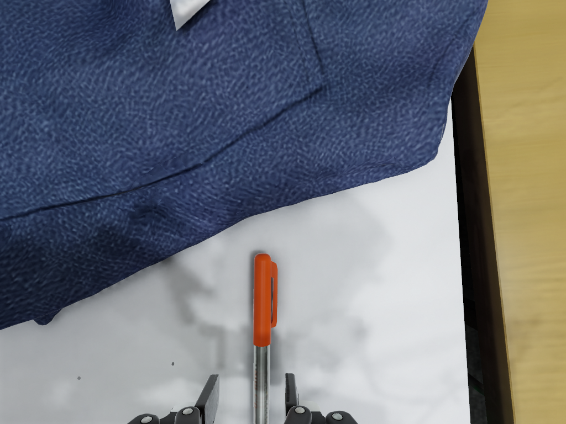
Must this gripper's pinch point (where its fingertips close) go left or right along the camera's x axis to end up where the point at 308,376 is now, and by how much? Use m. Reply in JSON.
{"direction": "right", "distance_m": 0.038}

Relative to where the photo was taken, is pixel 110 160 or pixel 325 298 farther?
pixel 325 298

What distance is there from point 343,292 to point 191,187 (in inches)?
5.18

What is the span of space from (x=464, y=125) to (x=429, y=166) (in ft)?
0.182

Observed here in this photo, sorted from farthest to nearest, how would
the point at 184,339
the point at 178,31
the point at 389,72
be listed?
the point at 184,339 > the point at 389,72 > the point at 178,31

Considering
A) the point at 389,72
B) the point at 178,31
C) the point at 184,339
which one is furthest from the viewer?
the point at 184,339

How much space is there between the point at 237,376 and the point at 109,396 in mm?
94

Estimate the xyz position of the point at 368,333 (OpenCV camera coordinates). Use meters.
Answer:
(0.063, 0.089, 0.206)

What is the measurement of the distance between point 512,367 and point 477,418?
3.210 ft

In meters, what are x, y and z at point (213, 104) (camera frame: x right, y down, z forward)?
(-0.039, -0.060, 0.156)

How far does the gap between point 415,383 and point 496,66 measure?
0.245 meters

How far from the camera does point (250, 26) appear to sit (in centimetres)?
14.7

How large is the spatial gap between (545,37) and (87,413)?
441mm

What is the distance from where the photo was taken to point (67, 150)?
16.0cm

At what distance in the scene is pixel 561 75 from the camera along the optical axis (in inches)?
8.32

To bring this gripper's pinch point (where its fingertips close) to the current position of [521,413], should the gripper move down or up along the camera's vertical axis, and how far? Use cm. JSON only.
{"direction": "down", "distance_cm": 2.5}

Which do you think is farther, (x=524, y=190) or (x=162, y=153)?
(x=524, y=190)

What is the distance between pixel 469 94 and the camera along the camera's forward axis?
22.1 cm

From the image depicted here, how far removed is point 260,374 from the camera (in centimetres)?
19.3

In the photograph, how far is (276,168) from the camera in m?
0.175

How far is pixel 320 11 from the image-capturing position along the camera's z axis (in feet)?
0.525

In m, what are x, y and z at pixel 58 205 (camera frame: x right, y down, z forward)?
(-0.137, -0.004, 0.170)

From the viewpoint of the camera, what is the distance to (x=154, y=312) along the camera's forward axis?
207 mm

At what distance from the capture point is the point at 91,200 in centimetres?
17.4

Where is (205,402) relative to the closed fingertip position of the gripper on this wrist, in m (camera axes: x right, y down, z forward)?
(-0.023, -0.014, -0.035)

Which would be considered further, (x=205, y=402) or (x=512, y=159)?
(x=512, y=159)

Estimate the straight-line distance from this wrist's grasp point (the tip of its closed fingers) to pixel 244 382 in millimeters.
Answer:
18
